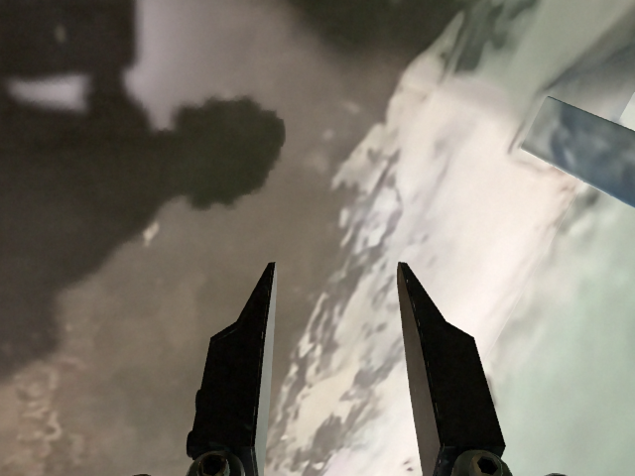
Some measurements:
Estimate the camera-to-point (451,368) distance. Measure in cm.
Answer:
11.2 centimetres
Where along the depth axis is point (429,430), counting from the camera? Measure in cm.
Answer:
10.8 centimetres
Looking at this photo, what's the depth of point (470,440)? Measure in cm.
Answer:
9.9 centimetres
